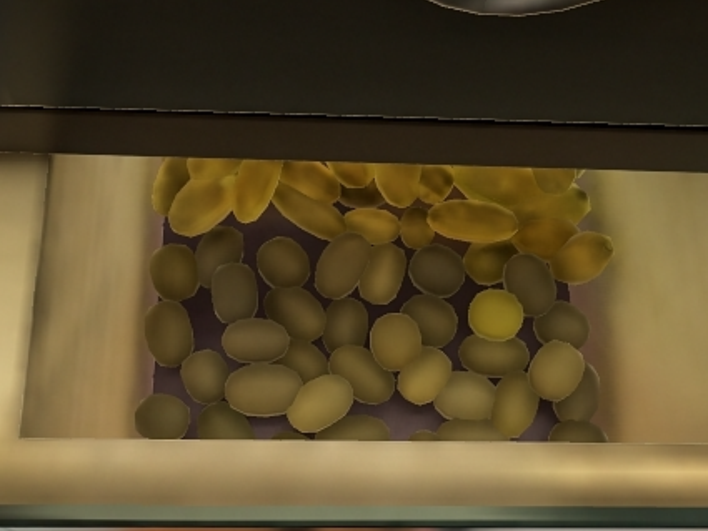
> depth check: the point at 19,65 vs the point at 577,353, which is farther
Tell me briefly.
My answer is the point at 577,353.
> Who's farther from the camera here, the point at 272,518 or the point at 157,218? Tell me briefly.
The point at 157,218 is further away.
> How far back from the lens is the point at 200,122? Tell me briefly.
Somewhere near 81 mm.
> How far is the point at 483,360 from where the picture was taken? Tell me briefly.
The point at 483,360 sits about 145 mm away.
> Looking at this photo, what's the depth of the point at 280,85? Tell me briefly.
About 74 mm from the camera.
